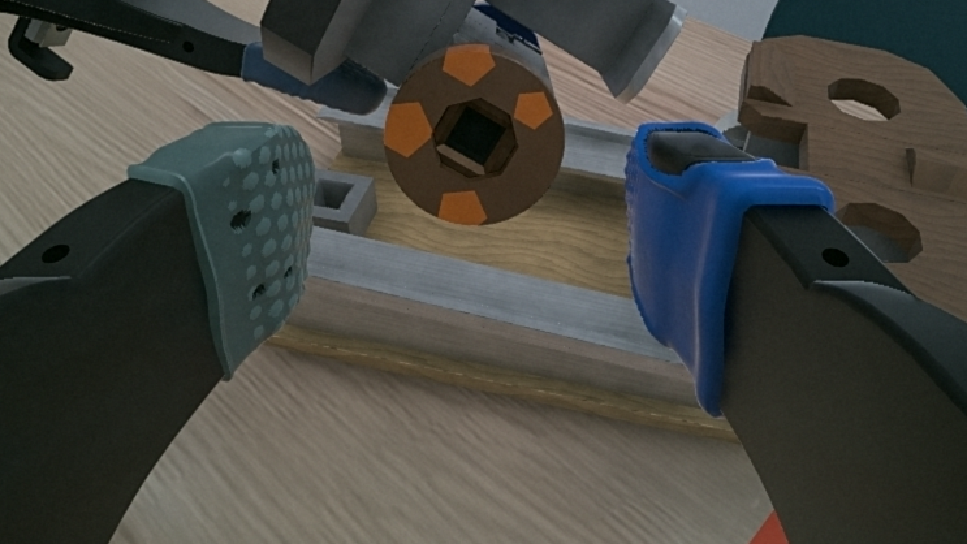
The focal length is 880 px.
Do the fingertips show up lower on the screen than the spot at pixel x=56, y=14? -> Yes.
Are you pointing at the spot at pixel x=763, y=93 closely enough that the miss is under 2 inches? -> no
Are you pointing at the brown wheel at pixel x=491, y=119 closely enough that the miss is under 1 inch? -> yes
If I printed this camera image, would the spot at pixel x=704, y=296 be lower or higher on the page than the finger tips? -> The spot at pixel x=704, y=296 is lower in the camera image.
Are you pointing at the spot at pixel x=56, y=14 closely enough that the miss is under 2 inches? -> no
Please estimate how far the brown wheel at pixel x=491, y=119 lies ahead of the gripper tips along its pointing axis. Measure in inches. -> About 1.3 inches, forward only.
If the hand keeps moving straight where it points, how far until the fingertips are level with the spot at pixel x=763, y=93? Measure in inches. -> Something like 6.4 inches.
